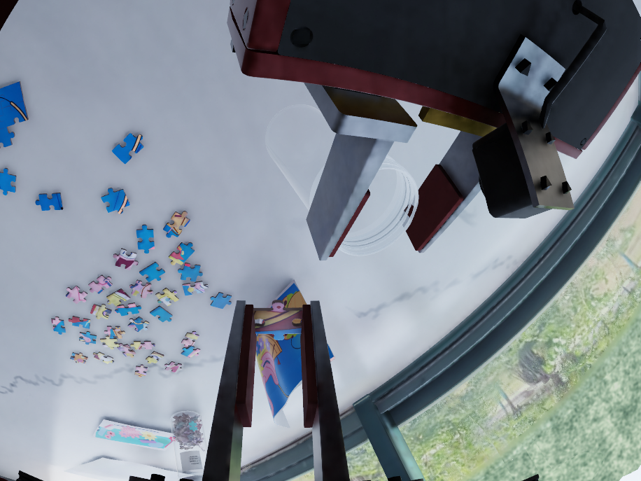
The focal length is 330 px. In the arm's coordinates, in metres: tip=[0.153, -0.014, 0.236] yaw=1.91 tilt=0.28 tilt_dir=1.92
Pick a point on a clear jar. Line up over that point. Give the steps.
Clear jar: at (180, 423)
Spot straight below the gripper: (225, 170)
Error right in the picture: about -0.125 m
Error up in the picture: about -0.378 m
Picture right, in the arm's axes = (cos(yaw), sin(yaw)) = (cos(1.91), sin(1.91)) = (-0.333, 0.943)
Picture up, in the arm's axes = (-sin(yaw), cos(yaw)) = (-0.943, -0.333)
Move = error right * picture right + error up * picture up = -0.125 * (-0.333, 0.943) + (-0.378) * (-0.943, -0.333) = (0.398, 0.008) m
Goal = tip + move = (0.153, -0.014) + (0.398, 0.008) = (0.551, -0.006) m
Length of the move = sqrt(0.398^2 + 0.008^2) = 0.398 m
Lined up to begin with (within 0.02 m)? 0.398 >= 0.02, so no
